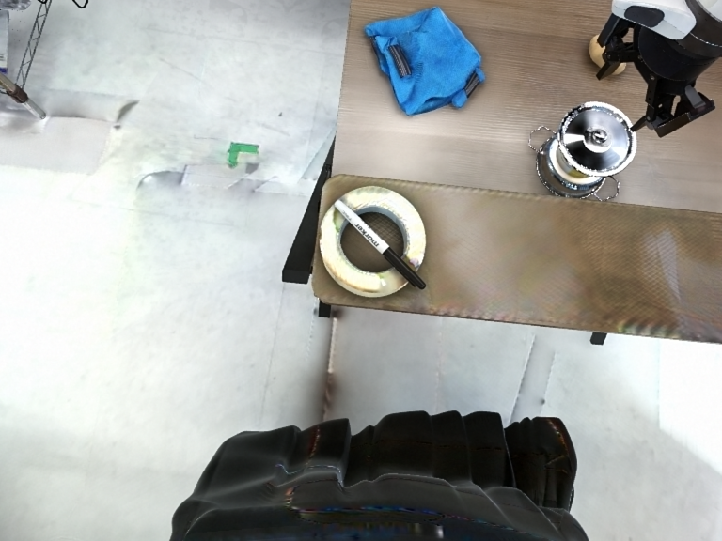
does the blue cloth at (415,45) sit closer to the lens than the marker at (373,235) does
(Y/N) N
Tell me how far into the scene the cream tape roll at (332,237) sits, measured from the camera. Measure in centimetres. 67.2 centimetres
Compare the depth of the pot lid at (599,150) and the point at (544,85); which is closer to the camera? the pot lid at (599,150)
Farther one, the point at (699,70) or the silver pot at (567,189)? the silver pot at (567,189)
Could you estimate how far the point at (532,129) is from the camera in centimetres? 86.4 centimetres
